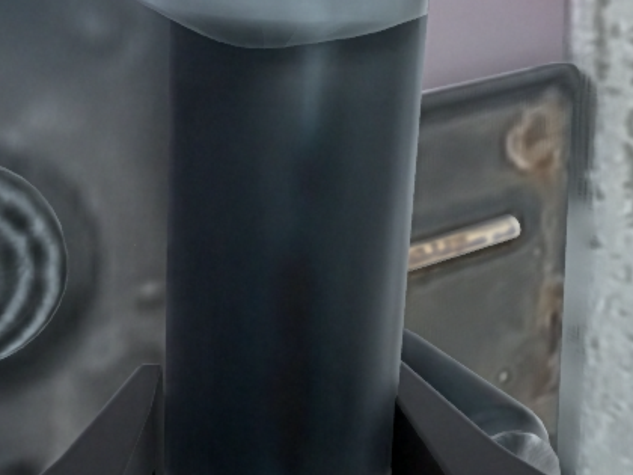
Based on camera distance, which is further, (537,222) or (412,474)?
(537,222)

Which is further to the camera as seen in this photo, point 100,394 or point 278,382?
point 100,394

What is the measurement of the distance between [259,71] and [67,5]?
0.06 meters

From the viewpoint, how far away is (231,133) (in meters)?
0.09

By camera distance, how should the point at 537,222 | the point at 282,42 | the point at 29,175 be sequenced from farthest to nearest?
the point at 537,222 > the point at 29,175 > the point at 282,42

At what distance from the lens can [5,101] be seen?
131 mm

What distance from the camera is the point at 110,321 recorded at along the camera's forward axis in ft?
0.50

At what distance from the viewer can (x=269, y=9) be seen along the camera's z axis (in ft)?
0.24

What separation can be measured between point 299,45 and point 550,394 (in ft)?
1.10

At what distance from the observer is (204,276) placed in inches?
3.63

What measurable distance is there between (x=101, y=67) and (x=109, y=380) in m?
0.05

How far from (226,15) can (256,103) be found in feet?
0.04

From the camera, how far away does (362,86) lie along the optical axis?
8.5 cm

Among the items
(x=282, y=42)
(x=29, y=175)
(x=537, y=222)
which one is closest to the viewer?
(x=282, y=42)

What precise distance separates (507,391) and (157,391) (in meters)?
0.28

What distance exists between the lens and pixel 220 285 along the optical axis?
91mm

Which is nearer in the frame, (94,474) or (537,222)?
(94,474)

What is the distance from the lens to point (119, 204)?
14.5cm

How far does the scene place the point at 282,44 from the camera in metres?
0.08

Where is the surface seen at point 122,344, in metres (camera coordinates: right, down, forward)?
(-0.033, 0.018, 0.154)

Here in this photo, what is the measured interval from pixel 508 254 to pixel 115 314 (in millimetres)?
227

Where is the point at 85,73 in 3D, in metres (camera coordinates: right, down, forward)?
(-0.036, -0.025, 0.137)

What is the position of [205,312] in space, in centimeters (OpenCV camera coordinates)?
(-1.2, 0.8, 9.3)
